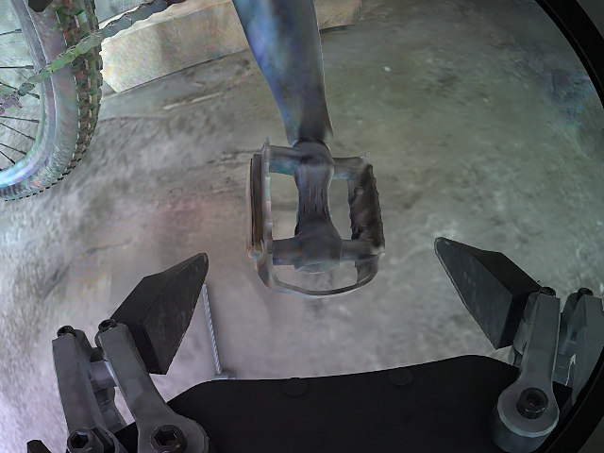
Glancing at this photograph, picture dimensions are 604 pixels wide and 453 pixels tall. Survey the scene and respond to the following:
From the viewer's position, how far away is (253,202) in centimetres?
16.0

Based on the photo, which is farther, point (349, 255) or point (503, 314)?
point (349, 255)

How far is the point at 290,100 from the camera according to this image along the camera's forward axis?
15.8 centimetres

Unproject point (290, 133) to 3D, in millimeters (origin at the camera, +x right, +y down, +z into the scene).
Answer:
(-7, -56, 182)

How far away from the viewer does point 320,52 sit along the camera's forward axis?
131 mm

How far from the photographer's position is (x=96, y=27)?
17.5 cm

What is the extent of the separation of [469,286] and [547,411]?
72 millimetres

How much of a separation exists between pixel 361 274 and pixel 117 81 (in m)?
0.431

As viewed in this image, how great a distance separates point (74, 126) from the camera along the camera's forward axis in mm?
240

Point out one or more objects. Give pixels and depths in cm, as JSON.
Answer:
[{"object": "bicycle", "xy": [268, 36], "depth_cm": 11.9}]

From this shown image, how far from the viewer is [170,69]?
1.251 feet

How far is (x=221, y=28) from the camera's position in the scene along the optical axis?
0.334 metres

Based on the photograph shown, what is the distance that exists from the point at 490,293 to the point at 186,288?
103 millimetres

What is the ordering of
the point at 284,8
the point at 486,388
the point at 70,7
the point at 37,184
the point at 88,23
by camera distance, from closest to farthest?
the point at 486,388 → the point at 284,8 → the point at 70,7 → the point at 88,23 → the point at 37,184

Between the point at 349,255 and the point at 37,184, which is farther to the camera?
the point at 37,184

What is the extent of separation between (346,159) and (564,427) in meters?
0.183

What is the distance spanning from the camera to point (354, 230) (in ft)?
0.629

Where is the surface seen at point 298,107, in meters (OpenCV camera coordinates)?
(-0.002, -0.065, 0.163)
